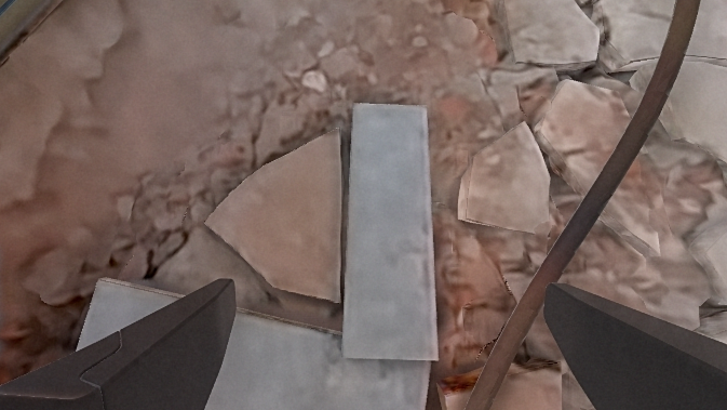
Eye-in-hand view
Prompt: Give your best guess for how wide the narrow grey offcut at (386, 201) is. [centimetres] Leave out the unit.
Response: 3.3

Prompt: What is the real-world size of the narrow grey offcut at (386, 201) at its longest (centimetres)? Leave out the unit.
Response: 9.6

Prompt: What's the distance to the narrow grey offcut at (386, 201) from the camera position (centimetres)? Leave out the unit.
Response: 15.0

